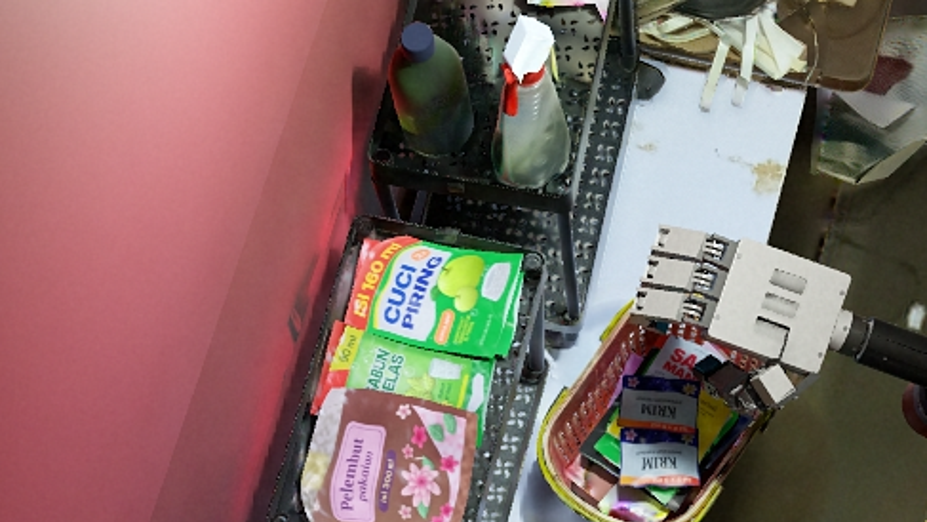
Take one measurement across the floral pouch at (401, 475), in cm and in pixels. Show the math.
Physical size: about 16.2 cm
Edge pixels: (308, 455), (468, 490)
Size in the image = sqrt((468 - 308)^2 + (490 - 455)^2) = 164 px
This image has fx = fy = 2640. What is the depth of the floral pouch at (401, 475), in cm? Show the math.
Distance = focal length * physical size / size in the image = 2640 * 16.2 / 164 = 260.8 cm
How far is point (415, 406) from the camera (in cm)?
259.4
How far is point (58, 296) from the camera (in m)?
1.852
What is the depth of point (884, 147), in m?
3.408
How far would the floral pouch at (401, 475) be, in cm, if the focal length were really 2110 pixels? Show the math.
Distance = focal length * physical size / size in the image = 2110 * 16.2 / 164 = 208.4 cm
